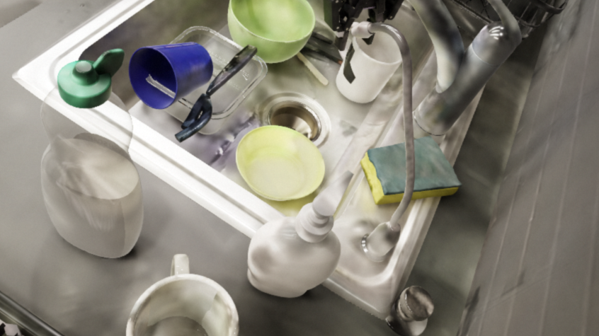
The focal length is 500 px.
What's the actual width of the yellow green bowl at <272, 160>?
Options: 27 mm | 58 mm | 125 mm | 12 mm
125 mm
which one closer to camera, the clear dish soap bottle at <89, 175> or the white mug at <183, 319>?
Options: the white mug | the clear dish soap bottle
the clear dish soap bottle
